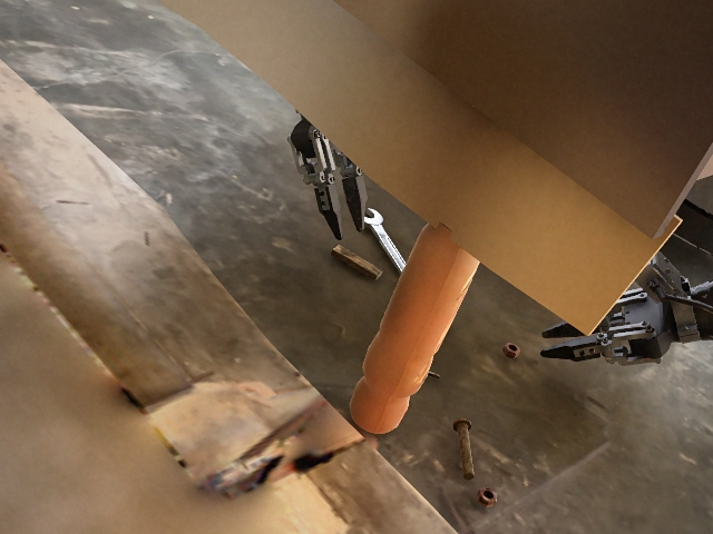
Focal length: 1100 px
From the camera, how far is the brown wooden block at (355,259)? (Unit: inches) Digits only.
46.7
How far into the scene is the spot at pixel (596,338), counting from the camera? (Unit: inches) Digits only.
43.7
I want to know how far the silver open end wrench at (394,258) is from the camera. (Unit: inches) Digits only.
48.0
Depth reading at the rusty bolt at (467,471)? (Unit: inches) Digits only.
38.4
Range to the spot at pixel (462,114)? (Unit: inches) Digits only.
33.2
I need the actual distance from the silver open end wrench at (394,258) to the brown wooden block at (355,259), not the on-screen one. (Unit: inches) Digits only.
2.1
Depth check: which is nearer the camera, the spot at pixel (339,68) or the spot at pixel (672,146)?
spot at pixel (672,146)
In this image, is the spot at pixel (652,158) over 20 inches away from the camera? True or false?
true
